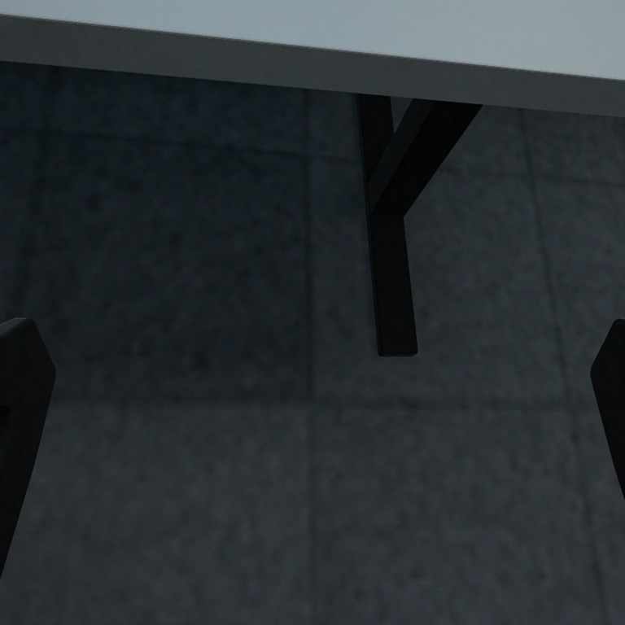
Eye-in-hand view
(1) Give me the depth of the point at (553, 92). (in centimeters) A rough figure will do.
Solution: 25
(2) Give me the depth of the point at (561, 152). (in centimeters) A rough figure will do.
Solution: 121
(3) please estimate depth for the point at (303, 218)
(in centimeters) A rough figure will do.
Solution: 103
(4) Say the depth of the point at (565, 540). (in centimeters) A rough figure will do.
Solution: 93
